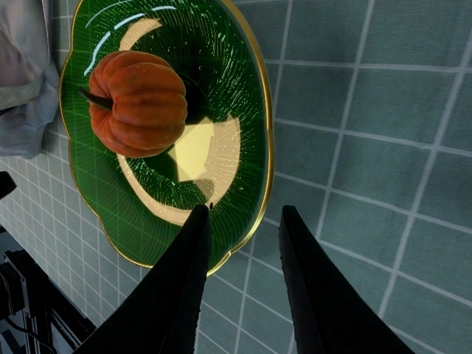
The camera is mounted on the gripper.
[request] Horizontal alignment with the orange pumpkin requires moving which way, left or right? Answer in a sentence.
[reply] The answer is left.
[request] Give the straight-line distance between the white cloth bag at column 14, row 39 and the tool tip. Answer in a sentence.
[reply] I'd put it at 38.6 cm.
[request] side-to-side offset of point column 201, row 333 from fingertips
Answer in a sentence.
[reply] That's 4.8 cm left.
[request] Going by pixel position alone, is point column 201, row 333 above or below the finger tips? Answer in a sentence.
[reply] In the picture, point column 201, row 333 is below the finger tips.
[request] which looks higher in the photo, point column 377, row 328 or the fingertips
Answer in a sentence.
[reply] In the photo, the fingertips appear higher than point column 377, row 328.
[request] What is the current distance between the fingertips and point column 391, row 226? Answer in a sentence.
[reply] I estimate 9.5 cm.
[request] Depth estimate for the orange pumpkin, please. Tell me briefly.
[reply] About 15.5 cm.
